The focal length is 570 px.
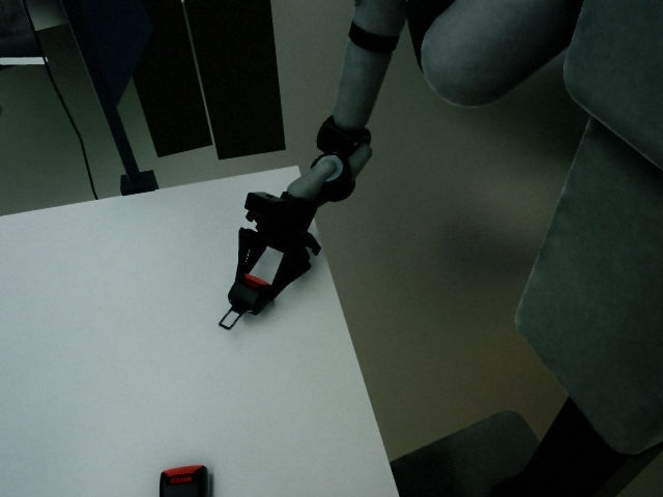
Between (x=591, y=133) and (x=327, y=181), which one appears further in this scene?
(x=327, y=181)

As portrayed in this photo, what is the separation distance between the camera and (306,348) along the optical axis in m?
0.76

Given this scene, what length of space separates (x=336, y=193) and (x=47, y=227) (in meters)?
0.48

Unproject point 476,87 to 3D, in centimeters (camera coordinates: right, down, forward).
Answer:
(10.8, -12.0, 42.7)

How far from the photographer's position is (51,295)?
833 millimetres

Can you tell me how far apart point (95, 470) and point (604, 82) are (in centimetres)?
64.8

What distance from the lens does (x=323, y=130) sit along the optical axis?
32.27 inches

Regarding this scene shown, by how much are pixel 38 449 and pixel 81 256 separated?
0.31m

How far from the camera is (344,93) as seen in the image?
2.529 ft

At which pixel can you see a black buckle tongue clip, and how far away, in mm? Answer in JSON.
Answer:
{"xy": [256, 291], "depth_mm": 769}

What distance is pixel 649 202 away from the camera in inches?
14.72

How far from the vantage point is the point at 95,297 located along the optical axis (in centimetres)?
82.9

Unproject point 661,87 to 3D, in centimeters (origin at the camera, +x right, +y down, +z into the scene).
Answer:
(17.5, -8.6, 30.4)

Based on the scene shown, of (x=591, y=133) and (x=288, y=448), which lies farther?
(x=288, y=448)

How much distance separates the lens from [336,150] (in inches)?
32.12

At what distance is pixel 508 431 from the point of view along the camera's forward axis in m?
1.25

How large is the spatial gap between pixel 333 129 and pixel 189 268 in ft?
0.98

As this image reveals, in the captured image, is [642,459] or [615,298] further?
[642,459]
